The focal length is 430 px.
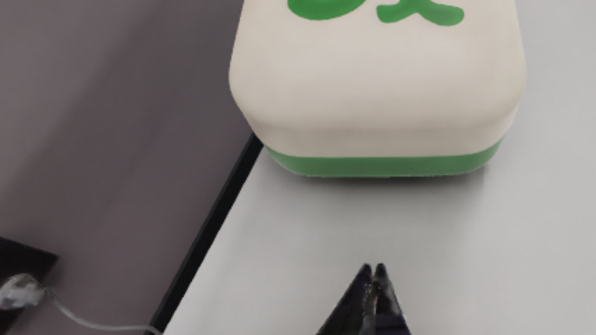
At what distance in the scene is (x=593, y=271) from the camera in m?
0.13

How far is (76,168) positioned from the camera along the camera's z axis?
0.58 metres

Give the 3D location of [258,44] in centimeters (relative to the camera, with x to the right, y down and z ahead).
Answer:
(-0.7, -3.4, 12.2)

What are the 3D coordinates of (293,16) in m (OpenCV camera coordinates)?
(0.002, -0.042, 0.120)

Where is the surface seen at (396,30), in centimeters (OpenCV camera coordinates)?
(2.8, -3.7, 11.0)

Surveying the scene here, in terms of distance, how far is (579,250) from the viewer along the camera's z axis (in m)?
0.13

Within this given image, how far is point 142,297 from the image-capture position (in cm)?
76.9

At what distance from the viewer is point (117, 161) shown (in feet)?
2.06

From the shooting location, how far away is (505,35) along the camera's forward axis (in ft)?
0.35

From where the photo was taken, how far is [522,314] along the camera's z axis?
129 millimetres

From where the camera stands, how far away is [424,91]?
107 mm

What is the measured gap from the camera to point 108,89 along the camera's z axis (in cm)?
57.7
